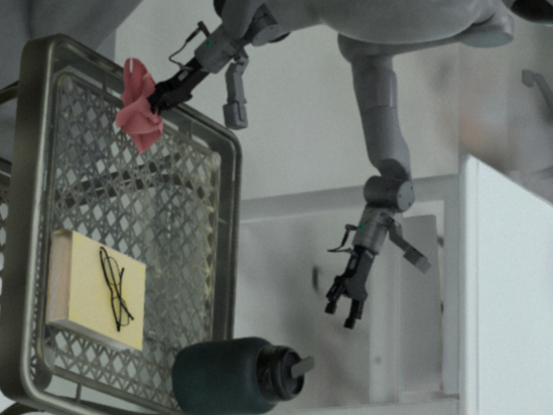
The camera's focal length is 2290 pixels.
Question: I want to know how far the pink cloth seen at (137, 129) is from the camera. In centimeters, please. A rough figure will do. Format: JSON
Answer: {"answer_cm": 404}

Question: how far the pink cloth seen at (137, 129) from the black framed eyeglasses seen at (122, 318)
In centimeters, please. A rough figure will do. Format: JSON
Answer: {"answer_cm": 36}

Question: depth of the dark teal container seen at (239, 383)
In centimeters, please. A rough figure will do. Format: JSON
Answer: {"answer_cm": 403}

